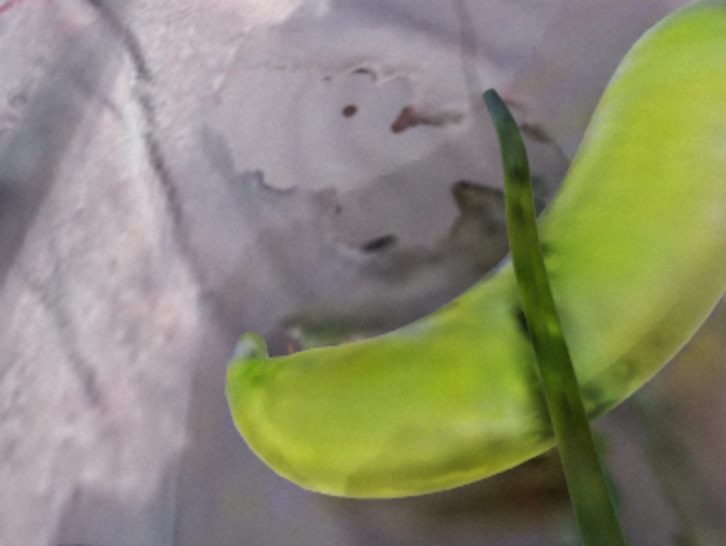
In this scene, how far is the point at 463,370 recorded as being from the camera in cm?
9.2

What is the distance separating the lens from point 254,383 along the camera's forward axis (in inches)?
4.22

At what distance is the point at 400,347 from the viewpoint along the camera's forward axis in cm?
9.9

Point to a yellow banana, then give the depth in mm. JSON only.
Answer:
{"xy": [700, 187], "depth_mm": 96}

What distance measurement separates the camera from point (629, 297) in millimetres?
92

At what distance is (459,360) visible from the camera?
93mm

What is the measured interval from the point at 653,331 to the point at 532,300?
0.025m

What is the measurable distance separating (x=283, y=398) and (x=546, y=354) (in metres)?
0.058

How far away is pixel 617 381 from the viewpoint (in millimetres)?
93

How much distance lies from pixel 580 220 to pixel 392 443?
6.5 centimetres

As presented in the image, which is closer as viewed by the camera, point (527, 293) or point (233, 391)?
point (527, 293)

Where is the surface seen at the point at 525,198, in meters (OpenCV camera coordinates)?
(0.033, -0.017, 0.091)

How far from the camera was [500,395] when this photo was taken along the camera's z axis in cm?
9.0

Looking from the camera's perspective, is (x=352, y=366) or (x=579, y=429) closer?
(x=579, y=429)

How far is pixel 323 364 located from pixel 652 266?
7.3 centimetres

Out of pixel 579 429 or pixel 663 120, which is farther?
pixel 663 120

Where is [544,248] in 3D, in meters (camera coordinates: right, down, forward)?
(0.040, -0.007, 0.100)

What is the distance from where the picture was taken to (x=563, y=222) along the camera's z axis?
0.334 feet
